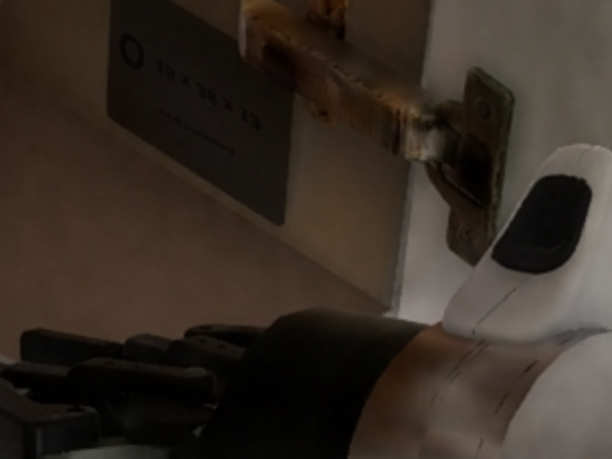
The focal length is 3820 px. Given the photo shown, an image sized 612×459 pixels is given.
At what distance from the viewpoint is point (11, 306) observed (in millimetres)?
1195

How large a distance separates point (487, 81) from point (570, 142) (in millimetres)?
35

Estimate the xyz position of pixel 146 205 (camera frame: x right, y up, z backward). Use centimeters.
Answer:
(-5.2, 0.8, -124.7)

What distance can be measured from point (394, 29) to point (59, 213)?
0.143 metres

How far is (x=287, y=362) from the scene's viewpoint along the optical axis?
977 mm

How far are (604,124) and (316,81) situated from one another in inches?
4.73

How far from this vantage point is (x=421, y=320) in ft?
3.913

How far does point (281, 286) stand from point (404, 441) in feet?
0.951

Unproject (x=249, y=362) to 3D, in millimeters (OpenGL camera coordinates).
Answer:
(-15, -34, -984)

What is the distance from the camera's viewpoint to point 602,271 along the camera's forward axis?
0.957 metres

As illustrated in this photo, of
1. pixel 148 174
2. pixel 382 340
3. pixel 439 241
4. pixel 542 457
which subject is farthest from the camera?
pixel 148 174

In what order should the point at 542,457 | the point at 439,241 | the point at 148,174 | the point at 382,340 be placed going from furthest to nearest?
1. the point at 148,174
2. the point at 439,241
3. the point at 382,340
4. the point at 542,457

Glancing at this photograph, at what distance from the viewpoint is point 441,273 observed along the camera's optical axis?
1.176 metres

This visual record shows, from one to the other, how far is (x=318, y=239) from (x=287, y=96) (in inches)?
1.94

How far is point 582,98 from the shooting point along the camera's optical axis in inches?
43.05

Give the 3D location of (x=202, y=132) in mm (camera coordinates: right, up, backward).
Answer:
(-33, 32, -1243)

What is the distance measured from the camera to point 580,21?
3.556ft

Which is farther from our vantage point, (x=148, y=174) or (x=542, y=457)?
(x=148, y=174)

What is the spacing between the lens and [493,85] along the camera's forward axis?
112.1cm

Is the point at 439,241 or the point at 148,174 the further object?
the point at 148,174

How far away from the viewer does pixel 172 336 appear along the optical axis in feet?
3.901

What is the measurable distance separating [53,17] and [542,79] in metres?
0.231
